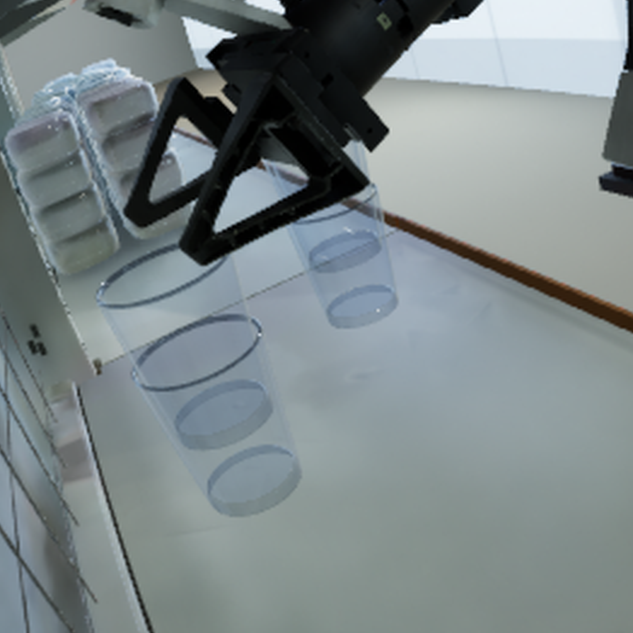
**Question:** farther from camera: the drinking glass @ <172, 308> or the point at <595, 312>?
**Answer:** point at <595, 312>

**Question:** Say which is nearer to the lens: the point at <286, 356> or the point at <479, 481>.
**Answer:** point at <479, 481>

**Question:** Of the point at <368, 8> and the point at <409, 286>, which sits deeper in the scene?
**Answer:** point at <409, 286>

**Question:** Say whether the point at <443, 308> sits closer to the lens than the point at <537, 518> does. Return a boolean.
**Answer:** False

**Question:** The point at <595, 312> to the point at <368, 8>, how far (inches)? Leave out the unit.
**Answer:** 9.0

**Question:** dist the point at <443, 308> to the drinking glass @ <172, 308> (inches)? Leave out the unit.
**Answer:** 9.5

